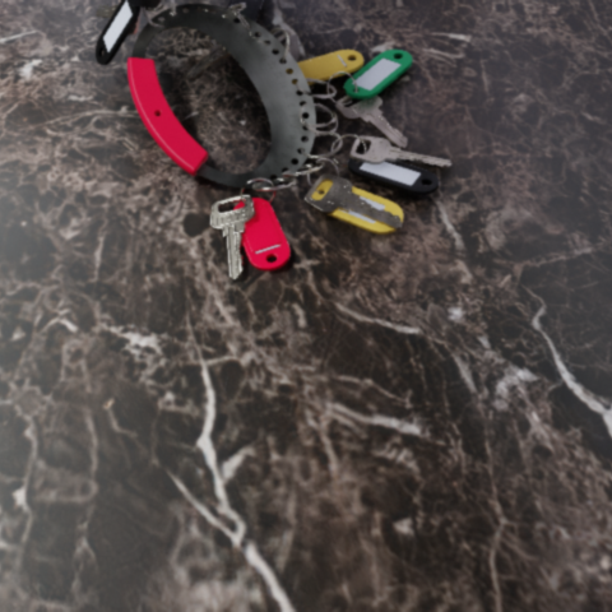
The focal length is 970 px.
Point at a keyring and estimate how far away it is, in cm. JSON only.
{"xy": [277, 107], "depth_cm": 54.1}
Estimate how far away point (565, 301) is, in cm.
45.3
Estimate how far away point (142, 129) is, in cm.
56.3
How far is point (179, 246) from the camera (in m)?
0.51
